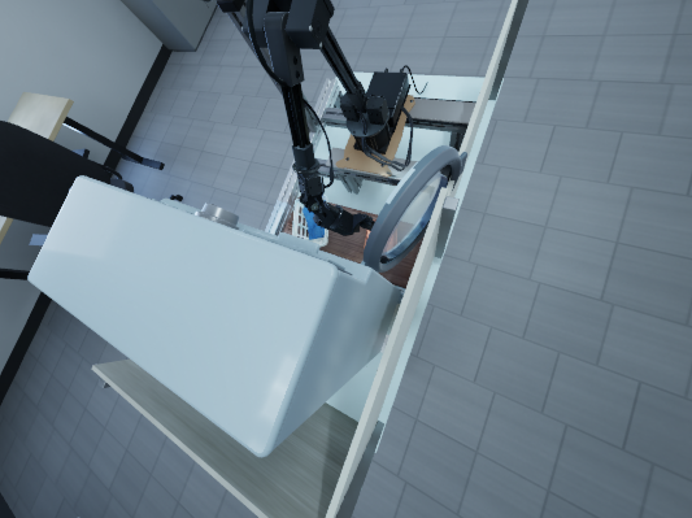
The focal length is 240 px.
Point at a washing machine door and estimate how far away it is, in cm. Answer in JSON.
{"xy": [420, 200], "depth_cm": 42.5}
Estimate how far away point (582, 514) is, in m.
1.056
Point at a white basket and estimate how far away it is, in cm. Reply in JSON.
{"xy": [320, 240], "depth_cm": 72.3}
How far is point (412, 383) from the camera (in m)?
1.355
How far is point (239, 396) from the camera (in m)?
0.178
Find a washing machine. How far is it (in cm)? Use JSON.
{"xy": [312, 320], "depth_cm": 17.3}
